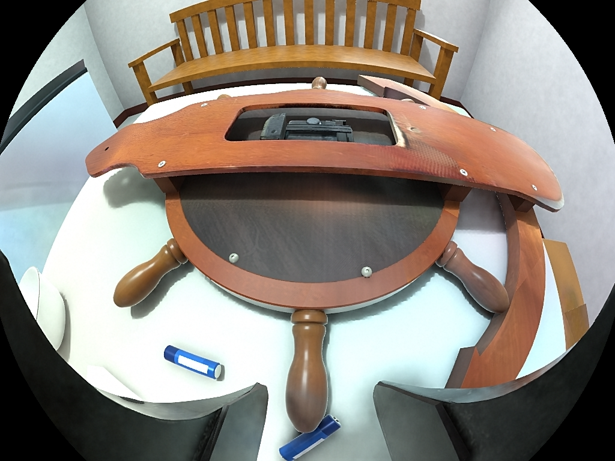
lens-to-small blue battery seen at 287,452 distance: 9.6 cm
Euclidean distance pixel 158,254 to the small blue battery seen at 287,452: 19.1 cm
pixel 158,254 distance to camera: 16.5 cm
depth reading for pixel 474,138: 19.7 cm
lens-to-pixel 145,94 distance: 101.2 cm
depth of pixel 200,201: 19.2 cm
sensor-to-pixel 367,170 distance: 16.3 cm
pixel 361,113 compared to pixel 399,35, nearer: pixel 361,113
